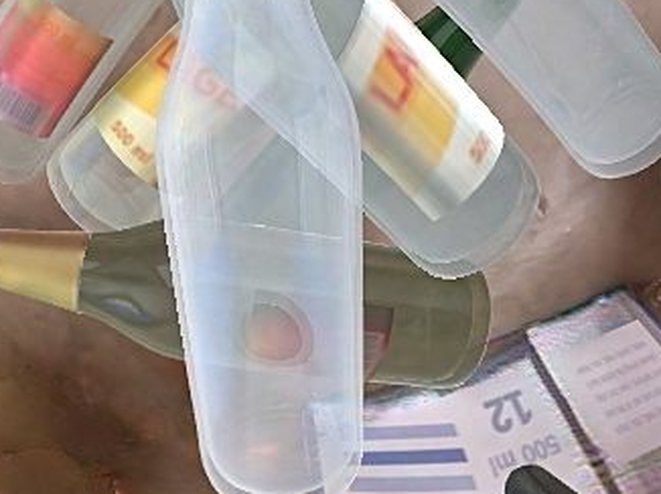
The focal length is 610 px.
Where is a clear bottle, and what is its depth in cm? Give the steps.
Pixel: (278, 268)
Edge pixels: (154, 145), (358, 130)
Apparent size = √((358 − 154)² + (145 − 130)²) = 205 px
Real size ≈ 6.5 cm
Depth = focal length × real size / apparent size = 610 × 6.5 / 205 = 19.3 cm
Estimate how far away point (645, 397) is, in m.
0.339
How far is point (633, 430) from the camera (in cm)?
32.3
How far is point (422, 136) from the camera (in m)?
0.232
